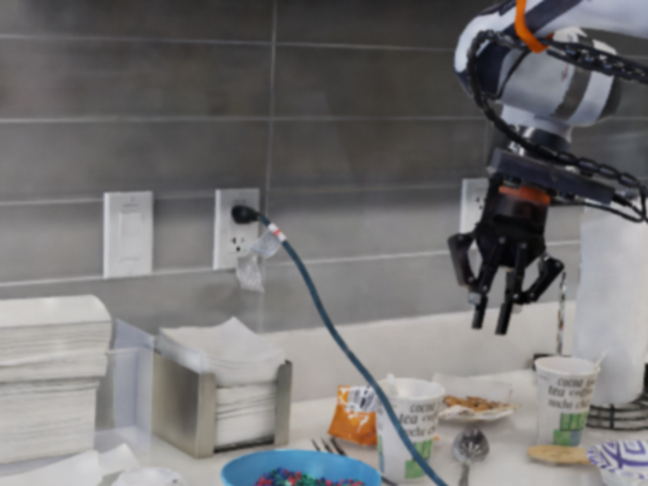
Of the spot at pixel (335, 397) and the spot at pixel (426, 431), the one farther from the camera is the spot at pixel (335, 397).
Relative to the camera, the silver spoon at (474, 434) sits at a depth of 1.84 m.
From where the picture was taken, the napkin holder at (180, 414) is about 1.77 m away.
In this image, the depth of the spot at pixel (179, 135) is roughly 1.86 m.
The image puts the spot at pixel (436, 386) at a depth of 1.73 m.
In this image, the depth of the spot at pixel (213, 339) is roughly 1.85 m.
